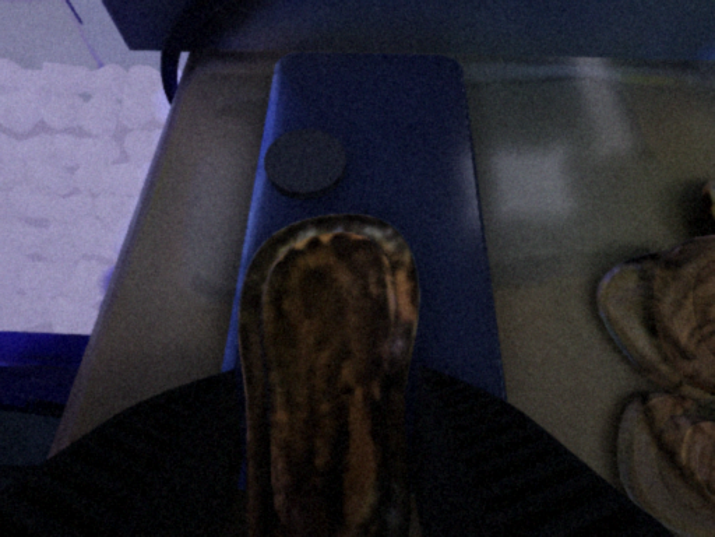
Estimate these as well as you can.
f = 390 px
Q1. Report the horizontal and vertical correction that brings the gripper in line with the cable.
A1. 2.4 in to the left / 3.9 in up

Q2. What is the depth gap between the gripper fingertips and the cable, along the approach direction only?
A2. about 4.3 in

